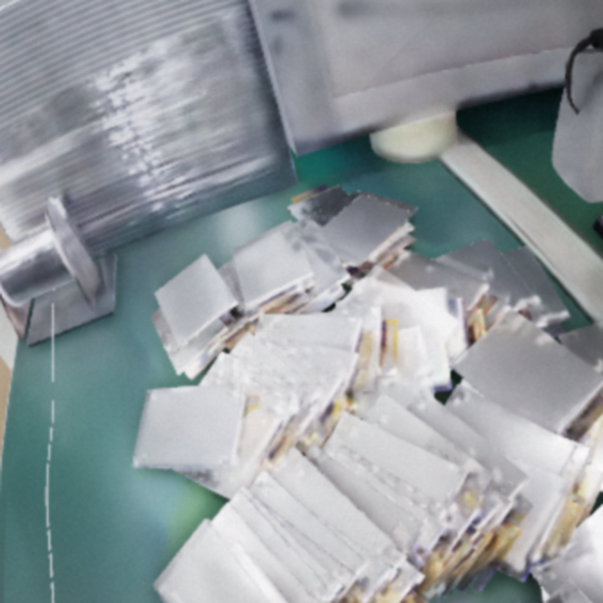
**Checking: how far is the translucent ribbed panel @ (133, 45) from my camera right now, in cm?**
Depth: 35.6 centimeters.

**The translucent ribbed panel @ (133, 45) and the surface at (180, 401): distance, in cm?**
Estimated: 26.6 centimeters.

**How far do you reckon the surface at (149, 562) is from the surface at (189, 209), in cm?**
approx 30.8 centimeters

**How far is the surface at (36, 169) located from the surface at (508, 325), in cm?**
That's roughly 37.7 centimeters.

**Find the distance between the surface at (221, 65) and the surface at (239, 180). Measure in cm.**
About 10.7 centimeters, straight-line.

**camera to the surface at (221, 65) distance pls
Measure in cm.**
About 38.5 centimeters from the camera.

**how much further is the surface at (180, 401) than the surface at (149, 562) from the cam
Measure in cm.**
5.6 centimeters behind.

